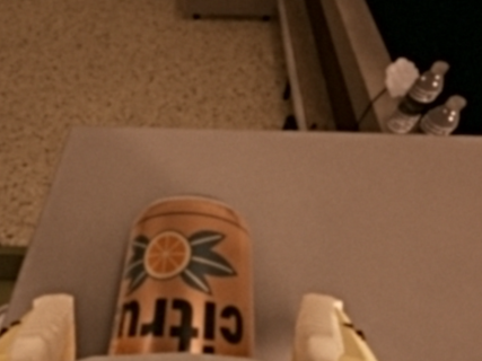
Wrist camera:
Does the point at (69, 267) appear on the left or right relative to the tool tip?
Left
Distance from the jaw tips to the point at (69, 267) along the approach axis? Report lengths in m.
Roughly 0.037m
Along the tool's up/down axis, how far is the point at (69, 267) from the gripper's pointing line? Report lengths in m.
Up 0.009m
